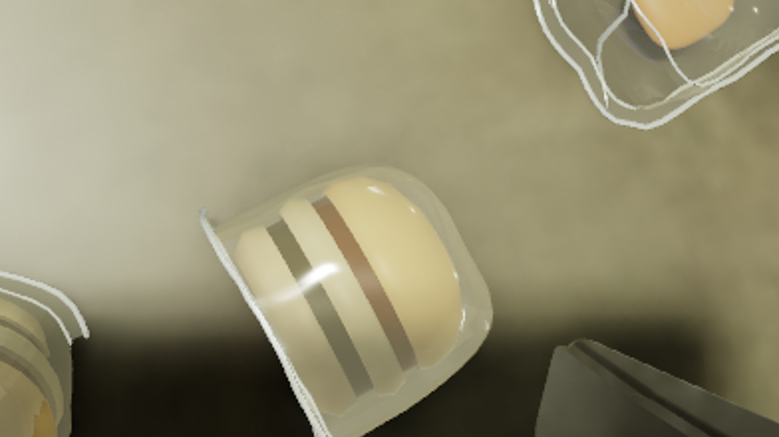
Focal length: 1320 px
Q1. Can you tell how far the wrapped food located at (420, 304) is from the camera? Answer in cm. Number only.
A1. 16.3

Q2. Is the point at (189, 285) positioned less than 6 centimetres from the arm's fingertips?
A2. no

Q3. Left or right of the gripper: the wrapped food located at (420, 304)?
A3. right

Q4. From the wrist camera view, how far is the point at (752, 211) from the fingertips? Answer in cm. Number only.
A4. 12.9

